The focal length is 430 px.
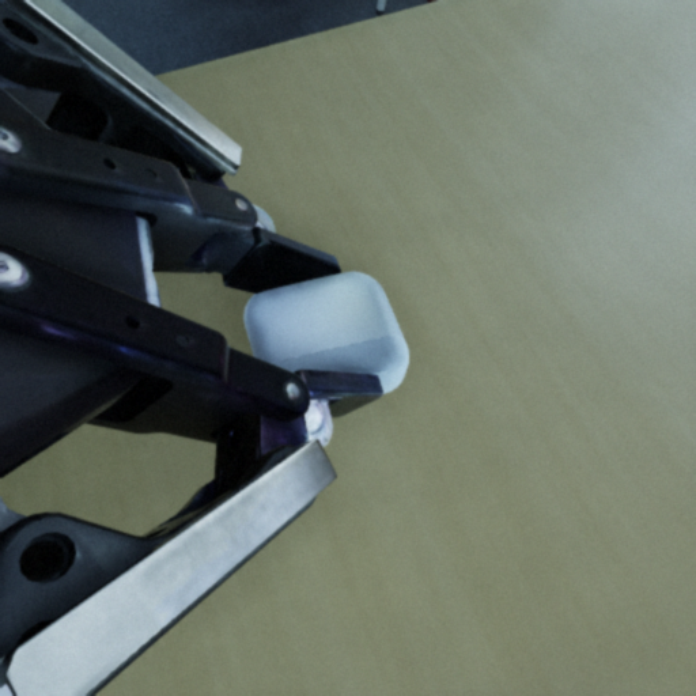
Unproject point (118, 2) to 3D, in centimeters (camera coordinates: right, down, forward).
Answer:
(-77.6, -117.3, 145.3)

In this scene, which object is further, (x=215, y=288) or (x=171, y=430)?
(x=215, y=288)

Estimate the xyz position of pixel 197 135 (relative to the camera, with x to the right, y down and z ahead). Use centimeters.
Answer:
(-4.0, -5.6, 11.3)

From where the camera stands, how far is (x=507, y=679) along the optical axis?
14.1 centimetres

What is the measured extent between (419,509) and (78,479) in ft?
0.43

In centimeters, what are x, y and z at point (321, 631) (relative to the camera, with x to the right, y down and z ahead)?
(-0.9, 9.7, 14.6)

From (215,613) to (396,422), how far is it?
0.09 m

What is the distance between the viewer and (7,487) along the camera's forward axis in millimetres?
164

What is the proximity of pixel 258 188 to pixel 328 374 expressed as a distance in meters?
0.15

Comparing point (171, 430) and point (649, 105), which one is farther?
point (649, 105)

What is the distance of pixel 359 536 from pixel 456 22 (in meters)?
0.32

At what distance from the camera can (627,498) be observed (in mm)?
164

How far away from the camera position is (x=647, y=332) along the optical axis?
0.19m

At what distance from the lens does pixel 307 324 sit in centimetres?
14.1

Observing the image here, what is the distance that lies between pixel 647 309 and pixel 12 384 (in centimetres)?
23.1

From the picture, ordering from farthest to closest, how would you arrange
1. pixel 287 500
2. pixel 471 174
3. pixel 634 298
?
pixel 471 174 > pixel 634 298 > pixel 287 500

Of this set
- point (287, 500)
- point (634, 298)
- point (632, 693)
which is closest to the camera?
point (287, 500)

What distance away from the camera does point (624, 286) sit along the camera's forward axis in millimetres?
202

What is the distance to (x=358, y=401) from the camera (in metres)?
0.13

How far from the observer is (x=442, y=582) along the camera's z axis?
0.15 metres

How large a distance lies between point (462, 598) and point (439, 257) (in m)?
0.14

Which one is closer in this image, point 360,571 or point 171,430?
point 171,430

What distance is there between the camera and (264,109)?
24.8 cm
